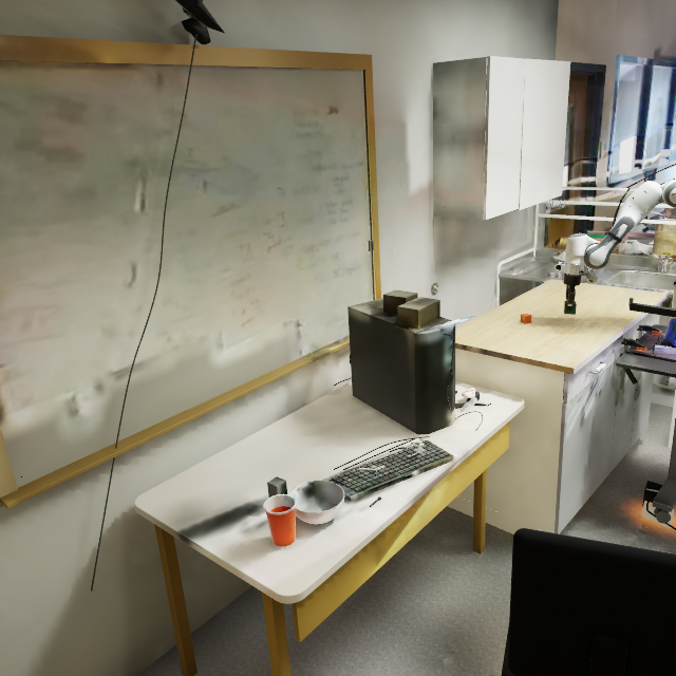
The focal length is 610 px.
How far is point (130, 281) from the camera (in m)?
1.942
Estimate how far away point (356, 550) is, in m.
1.762
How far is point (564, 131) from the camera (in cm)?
362.0
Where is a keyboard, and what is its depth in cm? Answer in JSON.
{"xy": [385, 477], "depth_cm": 203.9}
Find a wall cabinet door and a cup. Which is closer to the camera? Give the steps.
Wall cabinet door: at (533, 181), depth ≈ 341.8 cm
Cup: at (285, 503), depth ≈ 180.4 cm
Depths: 180.4 < 341.8
Answer: cup
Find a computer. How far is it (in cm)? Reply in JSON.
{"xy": [392, 378], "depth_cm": 240.7}
